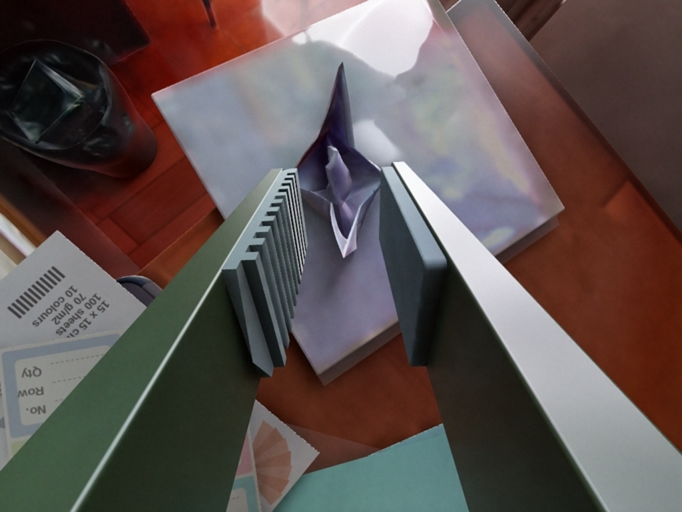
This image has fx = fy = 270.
hey which is further back, the purple paper boat at x=338, y=171 or point x=228, y=43 Answer: Point x=228, y=43.
Which has the lower depth value, the bin at x=94, y=115 or the white printed card at x=50, y=297? Answer: The white printed card.
Of point x=419, y=411 and point x=35, y=272, which one is farther from the camera? Answer: Point x=419, y=411.
Find the depth of point x=403, y=323. Answer: 5.1 centimeters.
Which of point x=291, y=484 or point x=198, y=43 is the shorter distance from the camera? Answer: Point x=291, y=484.
What's the camera depth reading for point x=57, y=5? Answer: 63.5 centimeters.
Now find how far the bin at x=94, y=115 is from the white printed card at x=50, y=297. Answer: 90.6 centimeters.
